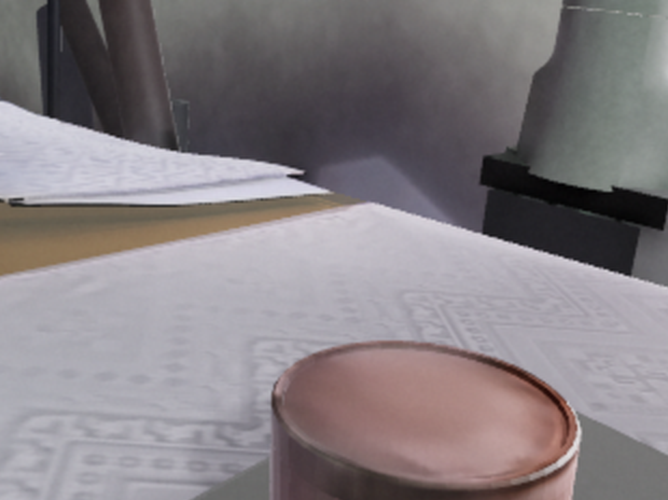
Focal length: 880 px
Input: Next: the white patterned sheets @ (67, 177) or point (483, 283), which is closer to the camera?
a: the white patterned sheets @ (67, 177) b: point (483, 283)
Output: b: point (483, 283)
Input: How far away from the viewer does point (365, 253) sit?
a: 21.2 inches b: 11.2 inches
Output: a: 21.2 inches
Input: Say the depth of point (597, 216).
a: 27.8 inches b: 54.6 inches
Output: a: 27.8 inches
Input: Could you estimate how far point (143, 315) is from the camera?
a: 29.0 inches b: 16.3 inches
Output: b: 16.3 inches
